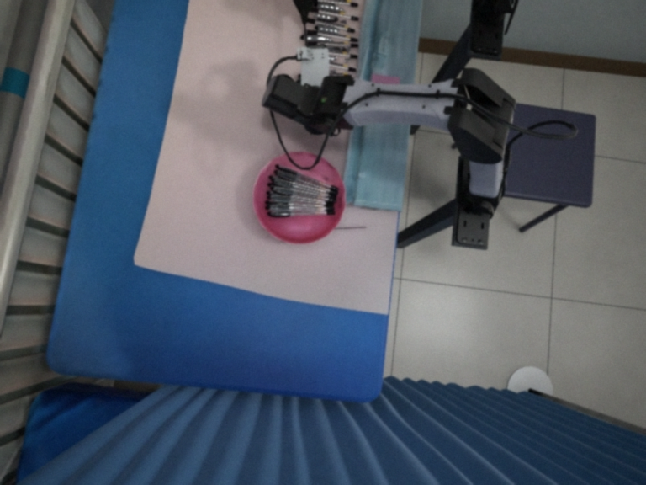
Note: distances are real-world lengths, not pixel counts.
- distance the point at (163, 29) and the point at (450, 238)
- About 1.241 m.
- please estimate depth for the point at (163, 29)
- About 1.089 m.
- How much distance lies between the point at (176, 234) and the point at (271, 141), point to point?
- About 0.297 m.
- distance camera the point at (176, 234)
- About 1.031 m.
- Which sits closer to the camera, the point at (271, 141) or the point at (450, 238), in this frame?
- The point at (271, 141).
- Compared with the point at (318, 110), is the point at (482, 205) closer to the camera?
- No.
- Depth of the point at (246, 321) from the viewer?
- About 1.021 m.
